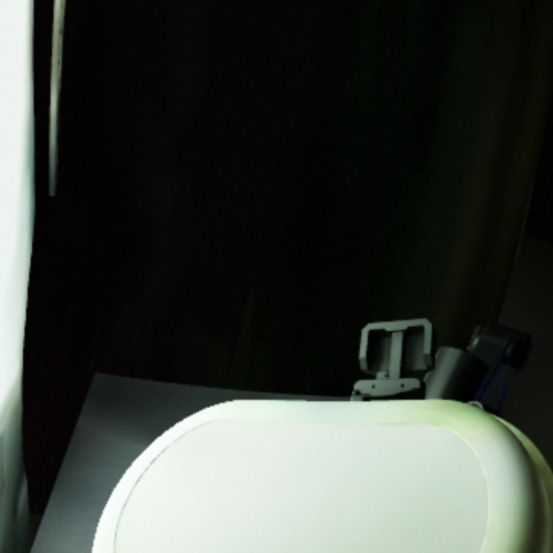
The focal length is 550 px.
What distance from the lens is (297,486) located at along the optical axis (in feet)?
1.056

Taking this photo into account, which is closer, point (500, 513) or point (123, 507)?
point (500, 513)

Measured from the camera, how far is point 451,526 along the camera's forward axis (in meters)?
0.262

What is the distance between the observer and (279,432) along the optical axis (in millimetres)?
361

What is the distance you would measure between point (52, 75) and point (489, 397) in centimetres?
77.7

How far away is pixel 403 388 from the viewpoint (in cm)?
42.7

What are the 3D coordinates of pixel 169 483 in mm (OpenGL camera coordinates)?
(-67, -144, -359)

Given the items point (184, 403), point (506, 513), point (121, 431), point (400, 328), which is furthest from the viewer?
point (184, 403)

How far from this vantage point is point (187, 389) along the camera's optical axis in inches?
44.78

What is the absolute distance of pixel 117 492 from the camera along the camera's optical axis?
0.367 m

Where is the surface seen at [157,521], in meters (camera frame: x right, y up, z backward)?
(-0.071, -0.163, -0.336)

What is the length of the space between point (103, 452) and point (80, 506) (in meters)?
0.141

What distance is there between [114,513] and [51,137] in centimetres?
53.1

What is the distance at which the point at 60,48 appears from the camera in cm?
62.9

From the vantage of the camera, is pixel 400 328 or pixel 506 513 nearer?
pixel 506 513

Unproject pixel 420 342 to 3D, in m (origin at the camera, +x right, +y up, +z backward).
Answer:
(0.123, -0.059, -0.466)

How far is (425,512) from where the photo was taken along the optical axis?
27.4 cm

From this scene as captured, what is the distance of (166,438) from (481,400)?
38.4 centimetres

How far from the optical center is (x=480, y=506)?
263mm

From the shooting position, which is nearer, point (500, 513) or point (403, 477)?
point (500, 513)

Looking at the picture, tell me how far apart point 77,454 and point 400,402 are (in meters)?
0.695

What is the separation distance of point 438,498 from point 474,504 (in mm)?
20

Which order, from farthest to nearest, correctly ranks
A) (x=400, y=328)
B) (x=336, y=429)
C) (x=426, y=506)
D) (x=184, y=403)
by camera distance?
(x=184, y=403), (x=400, y=328), (x=336, y=429), (x=426, y=506)
